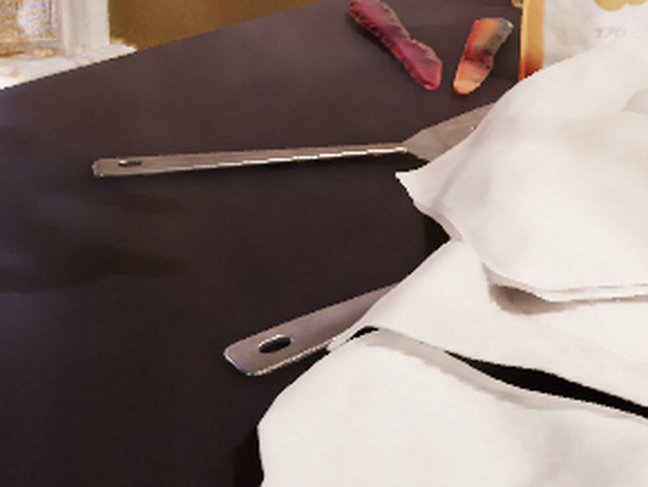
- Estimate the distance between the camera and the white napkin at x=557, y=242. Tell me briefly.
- 13.5 inches, roughly.
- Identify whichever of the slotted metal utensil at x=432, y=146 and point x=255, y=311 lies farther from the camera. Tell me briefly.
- I'd go with the slotted metal utensil at x=432, y=146.
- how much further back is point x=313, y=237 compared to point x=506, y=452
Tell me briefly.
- Roughly 5.2 inches farther from the camera.
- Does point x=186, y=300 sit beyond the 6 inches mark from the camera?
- yep
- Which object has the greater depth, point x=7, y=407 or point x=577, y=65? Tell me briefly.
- Point x=577, y=65, I'd say.
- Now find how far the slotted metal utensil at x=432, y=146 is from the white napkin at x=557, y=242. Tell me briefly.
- Around 6.5 inches, point to point.
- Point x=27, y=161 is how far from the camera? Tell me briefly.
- About 17.9 inches from the camera.
